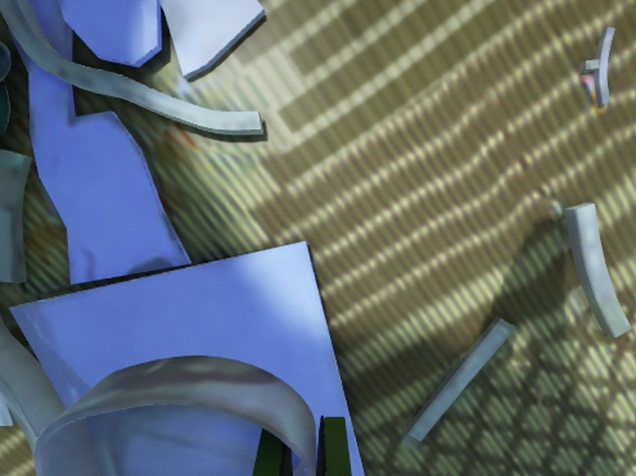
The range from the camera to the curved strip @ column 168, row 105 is 4.6 inches.
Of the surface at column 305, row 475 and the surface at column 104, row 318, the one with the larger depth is the surface at column 104, row 318.
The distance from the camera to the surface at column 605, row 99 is 4.9 inches.
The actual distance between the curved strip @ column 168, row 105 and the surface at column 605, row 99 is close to 8.4 inches.
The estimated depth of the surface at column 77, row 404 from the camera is 2.8 inches.
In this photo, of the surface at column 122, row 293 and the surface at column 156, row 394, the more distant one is the surface at column 122, row 293.
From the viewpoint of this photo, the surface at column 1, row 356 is 5.2 inches away.
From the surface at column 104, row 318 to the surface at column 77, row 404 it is 3.0 inches.
